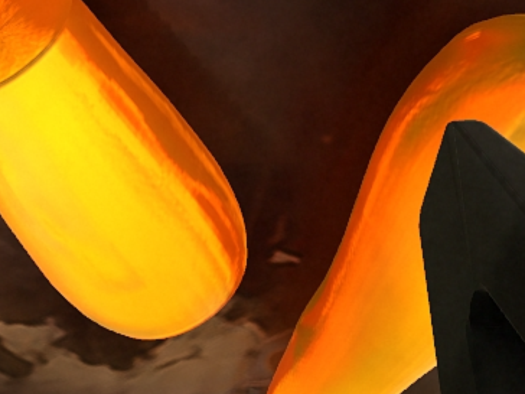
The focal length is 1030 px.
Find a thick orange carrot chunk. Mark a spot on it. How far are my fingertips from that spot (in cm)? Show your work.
Where the fingertips would meet: at (77, 176), depth ≈ 9.8 cm
Thick orange carrot chunk: at (95, 153), depth ≈ 24.1 cm
Ahead = object depth - fingertip depth = 24.1 - 9.8 = 14.3 cm
Right of the fingertips ≈ -0.1 cm
Down from the fingertips ≈ 0.3 cm
Straight-line distance = sqrt(ahead^2 + right^2 + down^2) = sqrt(14.3^2 + (-0.1)^2 + 0.3^2) = 14.3 cm
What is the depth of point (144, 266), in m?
0.257
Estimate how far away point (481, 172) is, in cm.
8.3
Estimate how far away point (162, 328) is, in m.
0.273
